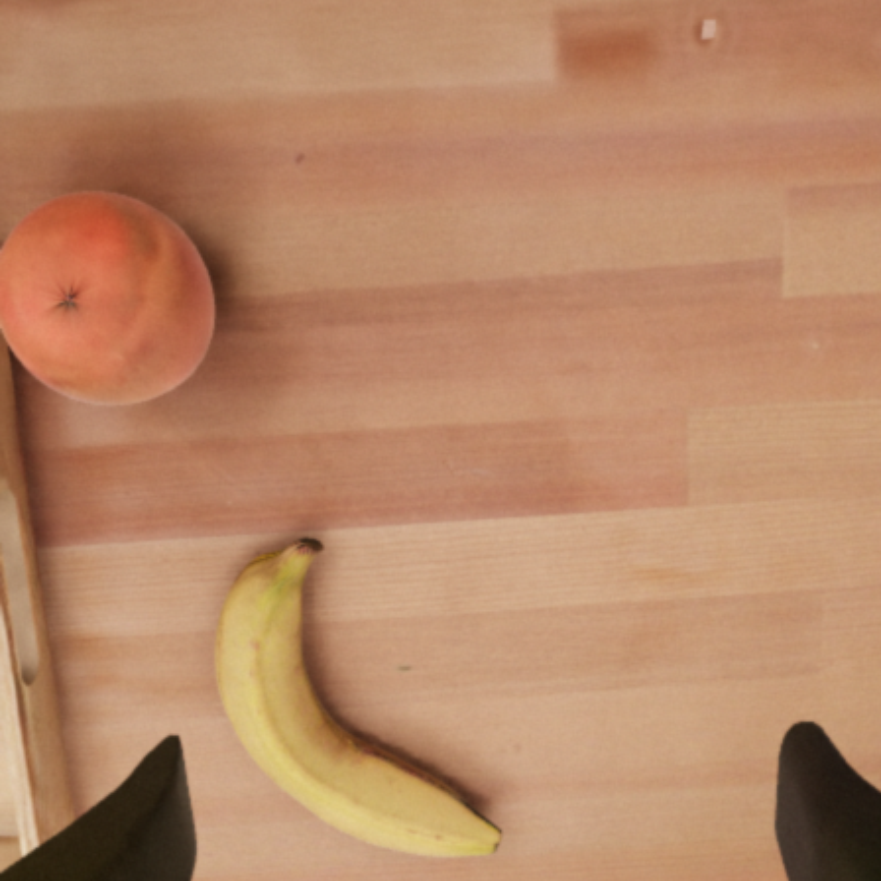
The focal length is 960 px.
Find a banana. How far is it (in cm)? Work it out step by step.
Position in the image: (293, 722)
Endpoints: (238, 574), (412, 853)
Apparent size = sqrt((412 - 238)**2 + (853 - 574)**2) = 329 px
True size ~ 14.7 cm
Distance = focal length * true size / apparent size = 960 * 14.7 / 329 = 42.9 cm
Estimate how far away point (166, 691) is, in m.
0.43
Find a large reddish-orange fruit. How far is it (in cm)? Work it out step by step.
Position in the image: (63, 303)
Endpoints: (107, 192), (107, 404)
Apparent size = 404 - 192 = 212 px
True size ~ 7.2 cm
Distance = focal length * true size / apparent size = 960 * 7.2 / 212 = 32.6 cm
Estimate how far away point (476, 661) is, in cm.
43.7
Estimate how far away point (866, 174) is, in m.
0.38
